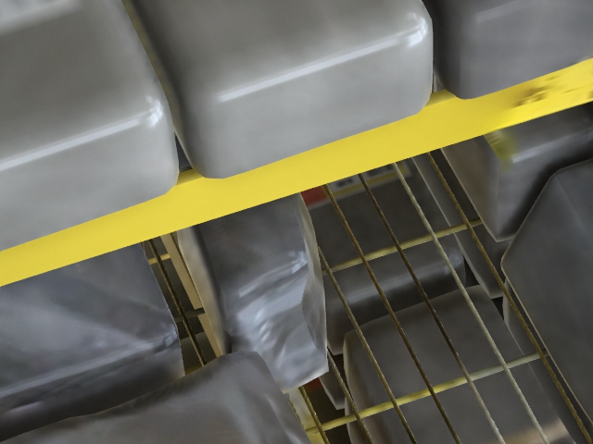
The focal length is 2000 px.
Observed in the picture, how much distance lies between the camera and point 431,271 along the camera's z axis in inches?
55.45

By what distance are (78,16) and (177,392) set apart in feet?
0.806

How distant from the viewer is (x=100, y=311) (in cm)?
113.5

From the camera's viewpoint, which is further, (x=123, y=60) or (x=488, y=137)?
(x=488, y=137)

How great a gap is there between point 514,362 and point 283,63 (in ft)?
1.126

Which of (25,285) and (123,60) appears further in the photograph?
(25,285)

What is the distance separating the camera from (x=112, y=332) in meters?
1.127

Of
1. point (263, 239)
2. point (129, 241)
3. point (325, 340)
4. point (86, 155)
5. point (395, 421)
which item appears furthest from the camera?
point (395, 421)

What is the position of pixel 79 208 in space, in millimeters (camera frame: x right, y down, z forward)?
(-103, -6, 947)

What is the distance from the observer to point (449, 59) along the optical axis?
3.195 feet

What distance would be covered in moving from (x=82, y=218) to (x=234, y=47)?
11.0 cm

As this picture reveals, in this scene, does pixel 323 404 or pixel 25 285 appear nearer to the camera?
pixel 25 285

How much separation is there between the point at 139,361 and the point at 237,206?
16.5 cm

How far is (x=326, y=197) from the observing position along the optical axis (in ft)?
4.741

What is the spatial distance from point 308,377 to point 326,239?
0.802ft

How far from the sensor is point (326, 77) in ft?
3.080

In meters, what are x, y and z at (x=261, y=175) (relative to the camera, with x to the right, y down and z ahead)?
(-0.017, -0.023, 0.989)

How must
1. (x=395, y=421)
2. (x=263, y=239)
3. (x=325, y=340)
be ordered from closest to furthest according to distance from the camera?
1. (x=263, y=239)
2. (x=325, y=340)
3. (x=395, y=421)

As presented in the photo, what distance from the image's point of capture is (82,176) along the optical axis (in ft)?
3.051

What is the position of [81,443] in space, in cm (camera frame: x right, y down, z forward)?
(-11.7, 12.0, 108.3)

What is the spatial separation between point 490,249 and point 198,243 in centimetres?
34.7

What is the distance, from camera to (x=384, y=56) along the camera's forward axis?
0.944 meters

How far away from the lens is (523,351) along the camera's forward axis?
141.7 centimetres
